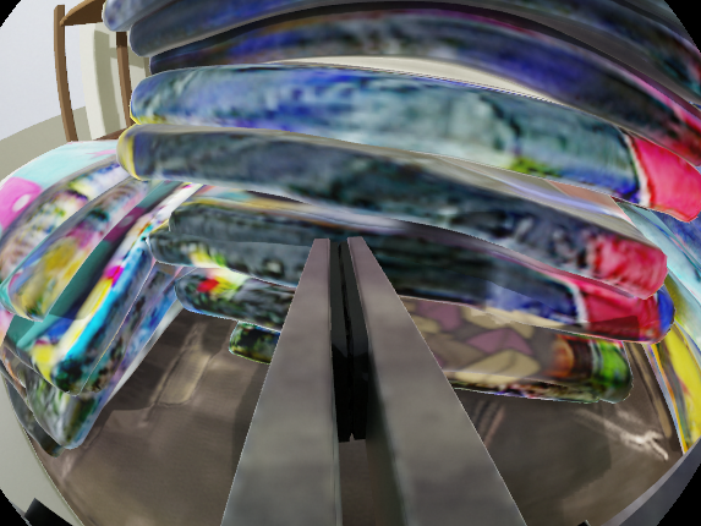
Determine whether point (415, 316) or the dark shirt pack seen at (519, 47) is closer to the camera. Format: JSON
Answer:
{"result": "dark shirt pack seen at (519, 47)"}
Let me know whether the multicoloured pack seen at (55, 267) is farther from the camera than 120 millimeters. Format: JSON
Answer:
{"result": false}
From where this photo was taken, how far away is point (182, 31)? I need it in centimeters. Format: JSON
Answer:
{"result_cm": 5.2}
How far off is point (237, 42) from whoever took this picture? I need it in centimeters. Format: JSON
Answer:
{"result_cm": 5.8}
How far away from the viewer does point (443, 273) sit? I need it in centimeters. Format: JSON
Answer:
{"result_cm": 7.5}
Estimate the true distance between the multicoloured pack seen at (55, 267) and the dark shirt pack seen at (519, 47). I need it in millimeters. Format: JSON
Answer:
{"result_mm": 148}
